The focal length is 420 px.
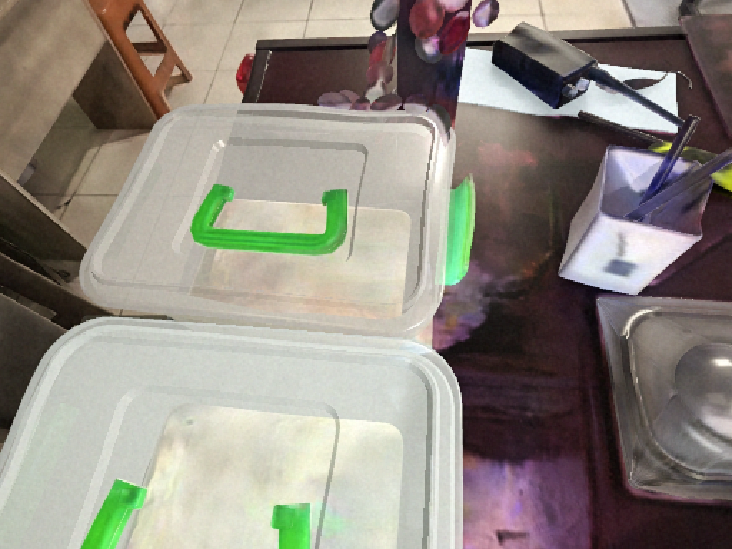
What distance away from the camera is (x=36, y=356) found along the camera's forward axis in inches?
21.19

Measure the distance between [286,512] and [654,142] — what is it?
50.4 centimetres

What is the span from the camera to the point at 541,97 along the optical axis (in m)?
0.509

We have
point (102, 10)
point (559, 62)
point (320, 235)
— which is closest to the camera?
point (320, 235)

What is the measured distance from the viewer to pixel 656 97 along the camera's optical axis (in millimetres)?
501

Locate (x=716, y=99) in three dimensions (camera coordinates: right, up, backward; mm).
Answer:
(407, 203, -489)

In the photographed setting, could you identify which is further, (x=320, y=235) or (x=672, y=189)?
(x=672, y=189)

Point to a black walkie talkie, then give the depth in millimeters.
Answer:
(545,79), 491 millimeters

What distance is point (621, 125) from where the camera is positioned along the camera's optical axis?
470 mm

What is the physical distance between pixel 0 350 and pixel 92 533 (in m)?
0.411

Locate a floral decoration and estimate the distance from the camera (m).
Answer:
[426, 49], 0.317 m

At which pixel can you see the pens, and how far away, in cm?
(665,198), 32.8 cm

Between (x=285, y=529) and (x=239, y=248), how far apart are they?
0.169 m

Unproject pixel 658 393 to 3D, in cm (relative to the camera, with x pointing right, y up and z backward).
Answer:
(23.0, -9.4, -33.2)

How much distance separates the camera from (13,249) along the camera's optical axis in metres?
1.332

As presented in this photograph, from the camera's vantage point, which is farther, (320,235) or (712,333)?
(712,333)

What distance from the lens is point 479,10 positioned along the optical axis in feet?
1.003

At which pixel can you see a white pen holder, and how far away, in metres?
[624,180], 0.364 metres

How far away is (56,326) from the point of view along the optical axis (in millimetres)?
574

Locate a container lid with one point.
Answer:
[279,223]

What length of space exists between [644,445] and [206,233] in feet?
1.167

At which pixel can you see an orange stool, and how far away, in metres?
(120, 16), 1.597 metres

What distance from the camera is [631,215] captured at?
1.140 ft
